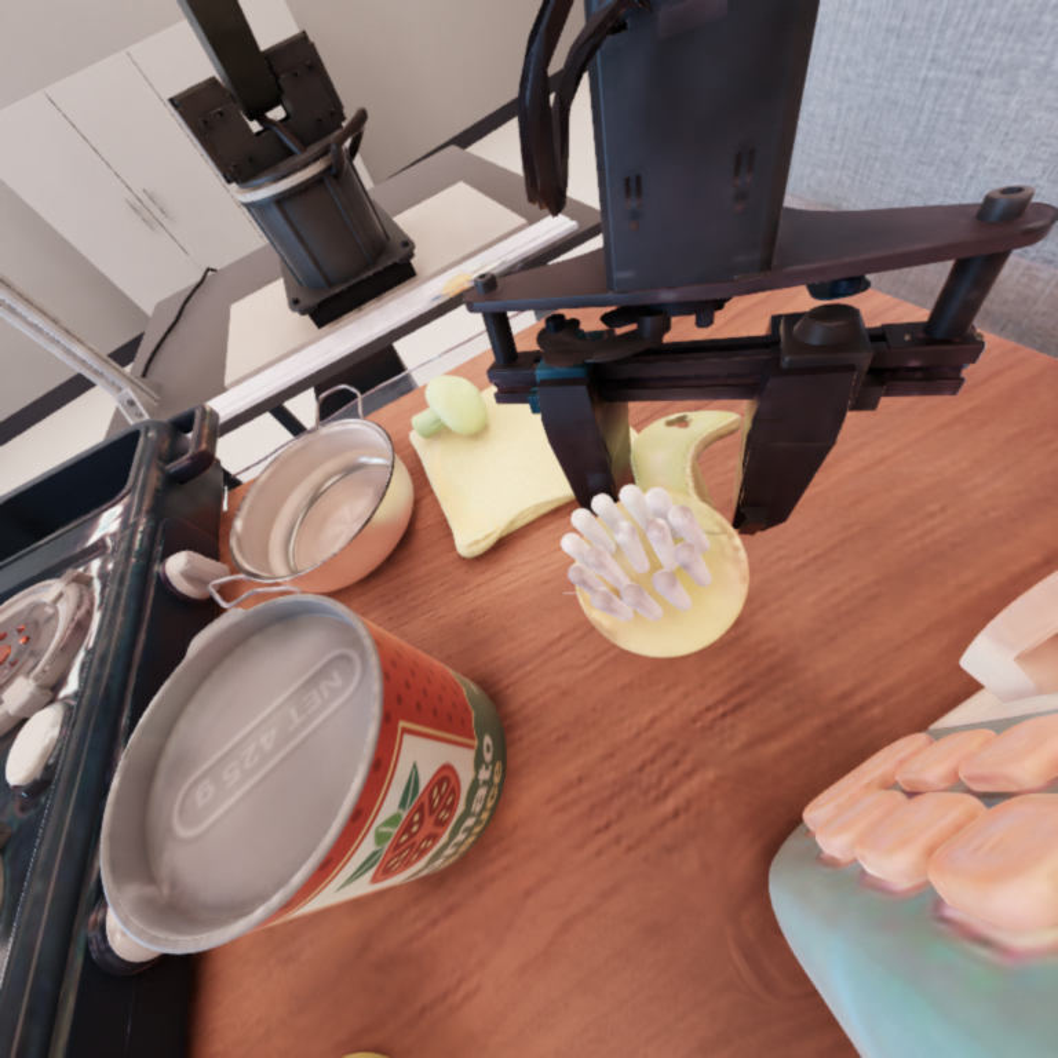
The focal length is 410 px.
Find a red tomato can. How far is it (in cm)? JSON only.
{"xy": [305, 769], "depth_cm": 8.6}
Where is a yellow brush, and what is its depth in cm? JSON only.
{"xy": [679, 599], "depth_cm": 8.8}
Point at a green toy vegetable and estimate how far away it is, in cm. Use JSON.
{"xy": [451, 407], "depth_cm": 20.7}
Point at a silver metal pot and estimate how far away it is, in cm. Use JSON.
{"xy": [338, 466], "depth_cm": 25.1}
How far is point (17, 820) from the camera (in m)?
0.139
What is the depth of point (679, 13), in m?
0.051
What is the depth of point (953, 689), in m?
0.121
